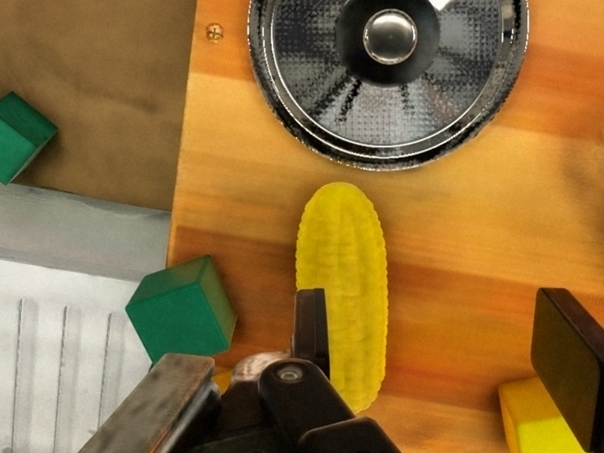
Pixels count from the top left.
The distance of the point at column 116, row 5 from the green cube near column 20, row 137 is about 7.9 centimeters.
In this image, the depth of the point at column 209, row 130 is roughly 24.9 centimeters.
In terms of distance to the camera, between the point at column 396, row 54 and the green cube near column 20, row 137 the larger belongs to the green cube near column 20, row 137.
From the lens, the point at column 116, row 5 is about 32.1 centimeters away.
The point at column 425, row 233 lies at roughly 26.0 centimeters from the camera.
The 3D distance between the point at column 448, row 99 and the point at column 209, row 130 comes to 8.9 centimeters.
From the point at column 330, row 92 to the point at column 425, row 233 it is 6.7 centimeters.
